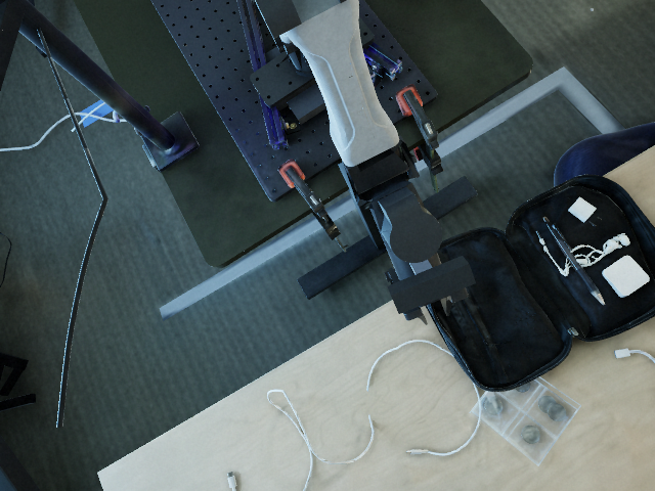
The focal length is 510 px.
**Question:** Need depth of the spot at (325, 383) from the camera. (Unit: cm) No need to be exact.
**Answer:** I'd say 77 cm.

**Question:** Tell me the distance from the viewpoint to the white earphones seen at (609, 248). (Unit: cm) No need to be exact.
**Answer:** Looks like 72 cm.

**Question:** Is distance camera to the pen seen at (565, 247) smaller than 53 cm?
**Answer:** No

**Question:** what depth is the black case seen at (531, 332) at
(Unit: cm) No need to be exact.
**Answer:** 71 cm or so.

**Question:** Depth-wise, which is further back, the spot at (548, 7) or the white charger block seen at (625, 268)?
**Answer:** It would be the spot at (548, 7).

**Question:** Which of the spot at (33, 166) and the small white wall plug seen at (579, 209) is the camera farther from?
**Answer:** That's the spot at (33, 166).

